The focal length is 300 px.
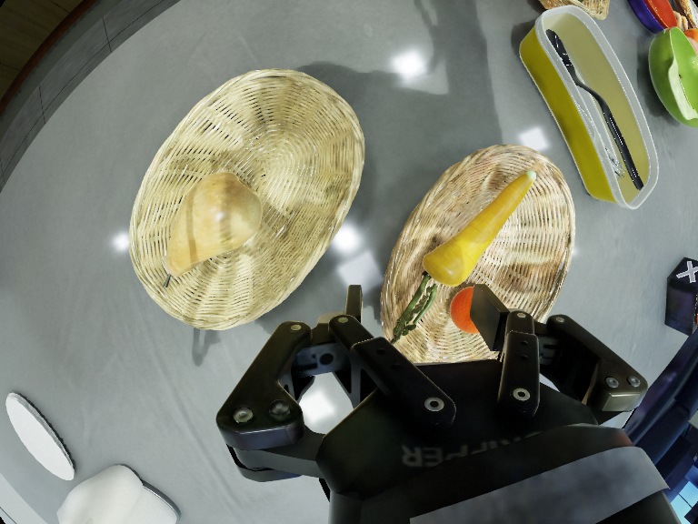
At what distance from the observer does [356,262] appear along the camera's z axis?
0.932 ft

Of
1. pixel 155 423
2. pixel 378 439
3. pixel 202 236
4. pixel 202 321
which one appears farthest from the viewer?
pixel 155 423

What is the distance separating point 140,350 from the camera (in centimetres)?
28.8

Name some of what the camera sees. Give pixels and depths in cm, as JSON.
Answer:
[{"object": "yellow-orange carrot", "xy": [482, 231], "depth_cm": 23.9}, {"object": "pear", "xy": [229, 207], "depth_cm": 20.1}, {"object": "black spoon", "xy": [614, 126], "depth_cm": 22.8}, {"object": "wicker basket", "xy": [332, 206], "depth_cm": 23.1}]

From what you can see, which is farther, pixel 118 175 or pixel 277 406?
pixel 118 175

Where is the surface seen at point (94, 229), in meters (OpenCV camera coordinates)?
(-0.299, -0.038, 0.257)

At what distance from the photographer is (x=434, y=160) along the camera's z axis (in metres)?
0.270

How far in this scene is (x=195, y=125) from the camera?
0.679 ft

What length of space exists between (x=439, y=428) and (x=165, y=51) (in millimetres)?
389

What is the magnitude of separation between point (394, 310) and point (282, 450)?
192 millimetres

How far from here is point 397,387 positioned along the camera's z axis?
0.243 feet

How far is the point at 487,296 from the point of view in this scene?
139 mm

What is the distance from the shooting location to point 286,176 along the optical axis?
0.259m

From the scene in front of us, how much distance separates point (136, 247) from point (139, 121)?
146 mm

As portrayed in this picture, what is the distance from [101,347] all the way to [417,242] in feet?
1.331

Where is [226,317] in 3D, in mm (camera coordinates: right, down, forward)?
(-106, 48, 239)

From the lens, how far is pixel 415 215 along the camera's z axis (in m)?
0.223

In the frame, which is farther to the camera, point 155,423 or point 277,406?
point 155,423
